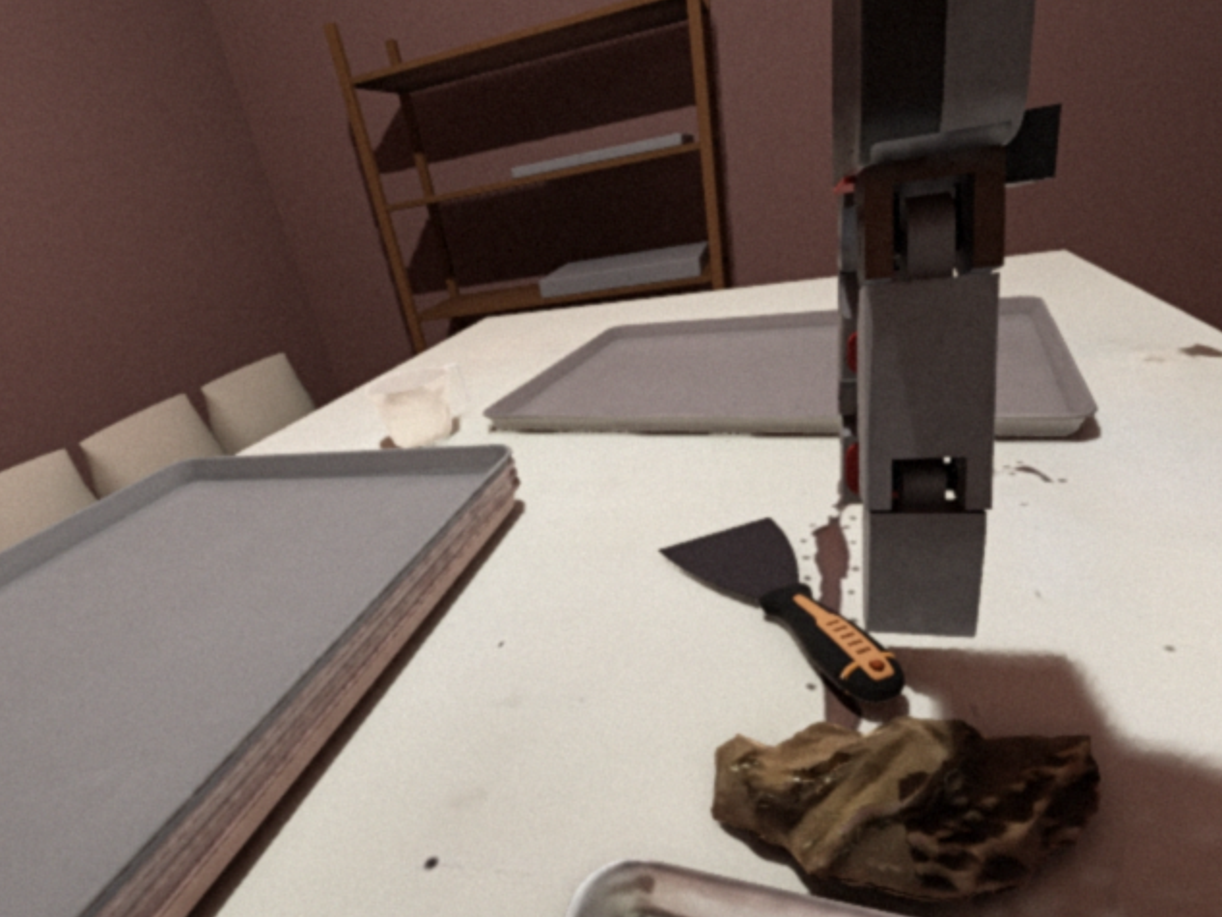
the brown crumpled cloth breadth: 7.4 centimetres
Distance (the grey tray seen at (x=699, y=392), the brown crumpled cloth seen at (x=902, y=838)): 64.9 centimetres
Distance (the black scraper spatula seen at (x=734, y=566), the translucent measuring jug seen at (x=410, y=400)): 50.6 centimetres
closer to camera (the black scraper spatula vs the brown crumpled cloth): The brown crumpled cloth
